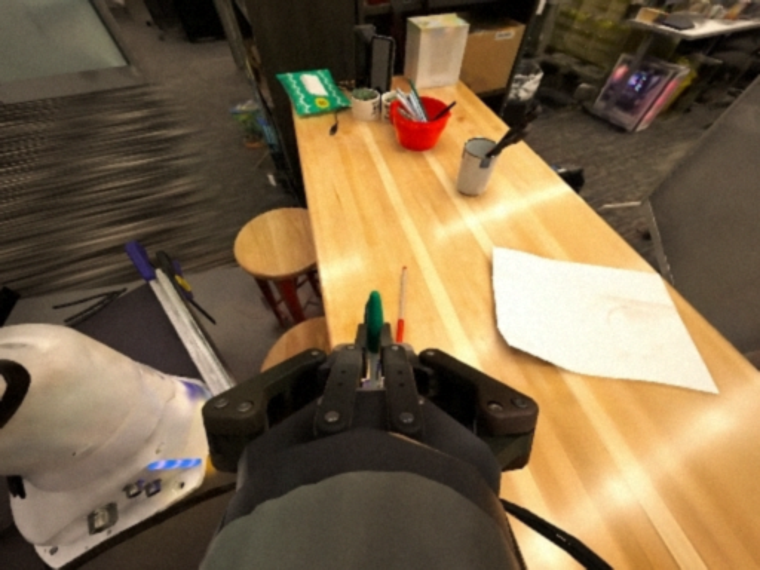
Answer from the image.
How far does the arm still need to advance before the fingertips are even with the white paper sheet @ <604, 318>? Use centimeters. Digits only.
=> 23.5
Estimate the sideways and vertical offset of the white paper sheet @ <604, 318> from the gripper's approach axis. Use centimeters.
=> 36.4 right / 7.7 down
